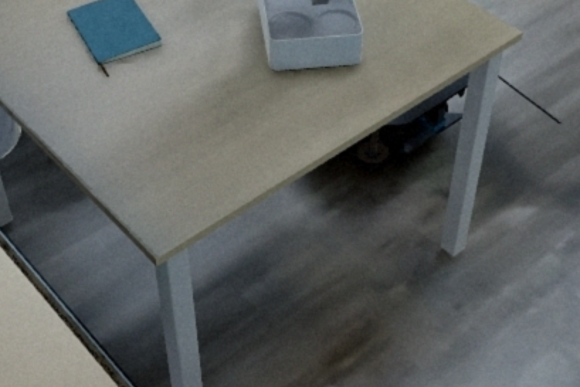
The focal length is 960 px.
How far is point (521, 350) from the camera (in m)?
2.450
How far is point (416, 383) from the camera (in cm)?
238.0
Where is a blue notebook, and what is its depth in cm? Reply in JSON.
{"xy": [111, 41], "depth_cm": 214.3}
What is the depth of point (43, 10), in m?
2.253
